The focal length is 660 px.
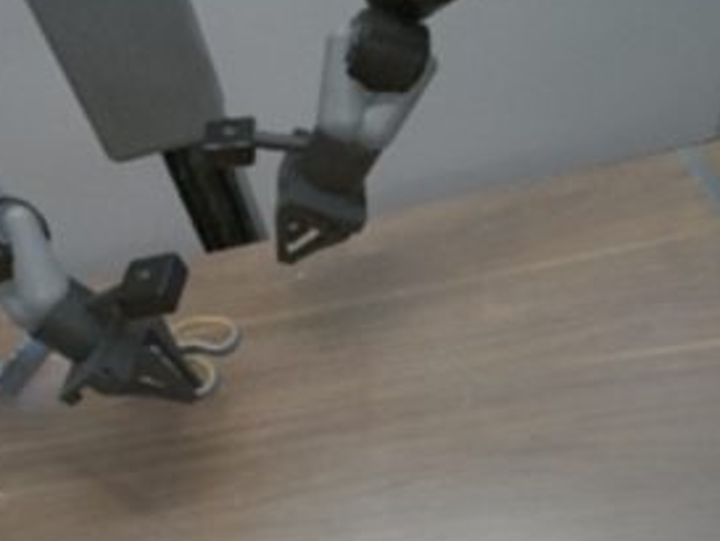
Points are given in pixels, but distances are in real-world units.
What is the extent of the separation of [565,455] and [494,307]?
5.65 inches

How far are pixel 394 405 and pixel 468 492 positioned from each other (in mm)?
89

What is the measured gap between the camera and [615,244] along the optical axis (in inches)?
26.26

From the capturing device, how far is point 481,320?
2.061 ft

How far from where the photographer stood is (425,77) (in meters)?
0.530

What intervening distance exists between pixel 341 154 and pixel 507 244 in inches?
8.88

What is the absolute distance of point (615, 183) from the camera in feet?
2.354

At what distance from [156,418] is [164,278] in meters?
0.227

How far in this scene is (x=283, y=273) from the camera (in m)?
0.700

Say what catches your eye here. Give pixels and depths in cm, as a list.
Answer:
- scissors [188,352]: 56.7 cm

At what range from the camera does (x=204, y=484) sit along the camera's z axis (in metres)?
0.547

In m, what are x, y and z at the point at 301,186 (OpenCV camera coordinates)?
(-0.052, -0.068, 0.543)

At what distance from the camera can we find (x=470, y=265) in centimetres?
67.3

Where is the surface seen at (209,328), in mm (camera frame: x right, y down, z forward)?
(-156, 60, 662)

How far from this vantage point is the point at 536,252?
673 millimetres
